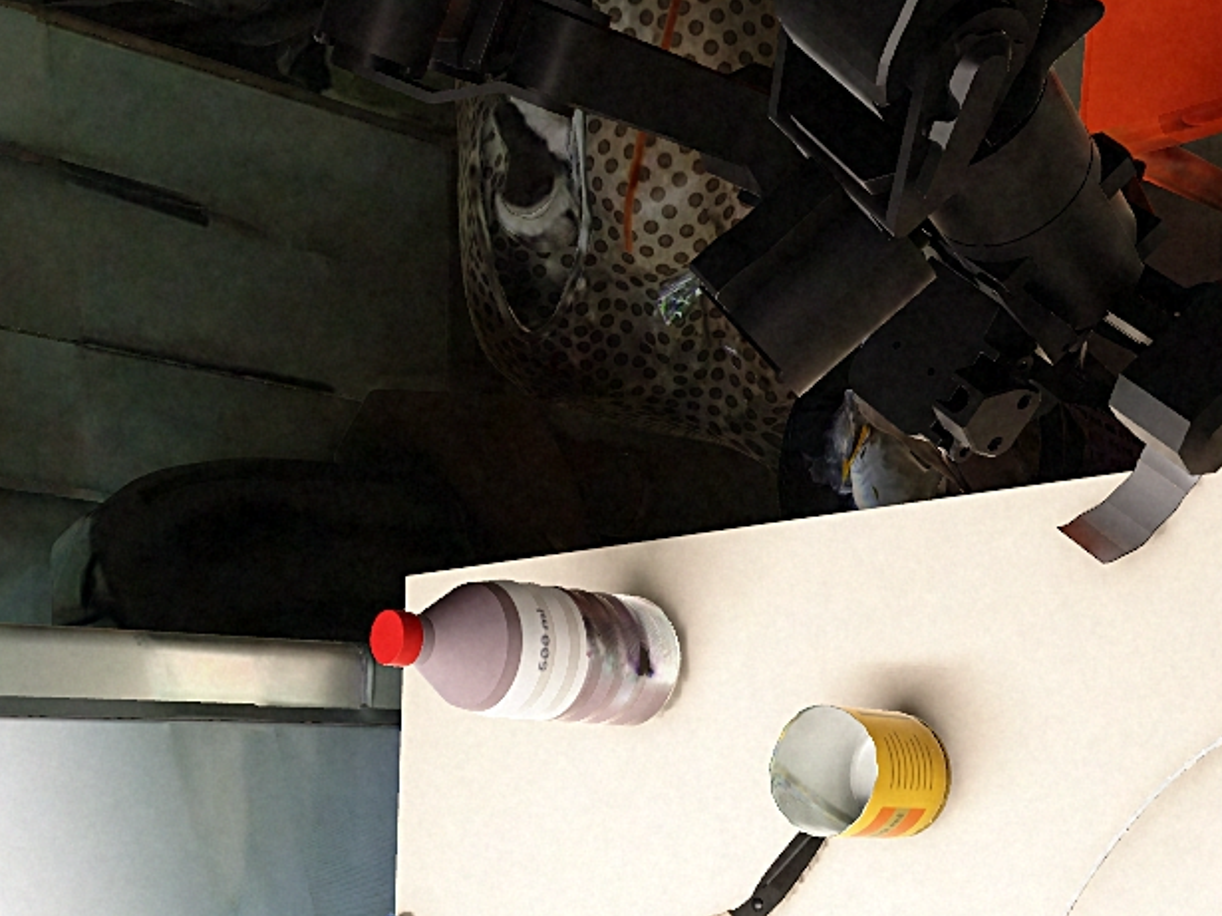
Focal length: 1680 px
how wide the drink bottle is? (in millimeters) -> 76
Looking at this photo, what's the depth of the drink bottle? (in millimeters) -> 929
